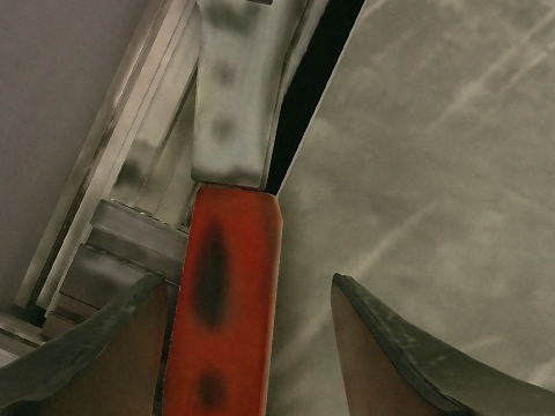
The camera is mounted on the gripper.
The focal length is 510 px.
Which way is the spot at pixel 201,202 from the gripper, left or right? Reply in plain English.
Relative to the gripper, the spot at pixel 201,202 is on the left.

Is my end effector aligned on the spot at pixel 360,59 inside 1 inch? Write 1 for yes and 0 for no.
0

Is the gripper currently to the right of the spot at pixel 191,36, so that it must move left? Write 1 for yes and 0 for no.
1

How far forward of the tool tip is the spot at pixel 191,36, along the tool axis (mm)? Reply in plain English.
To be level with the spot at pixel 191,36, the gripper must still advance 100 millimetres.

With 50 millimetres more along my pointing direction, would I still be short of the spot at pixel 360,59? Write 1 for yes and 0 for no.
1

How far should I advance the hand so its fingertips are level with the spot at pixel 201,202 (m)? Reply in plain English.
Only counting the approach direction, the spot at pixel 201,202 is forward of the fingertip plane by 0.04 metres.

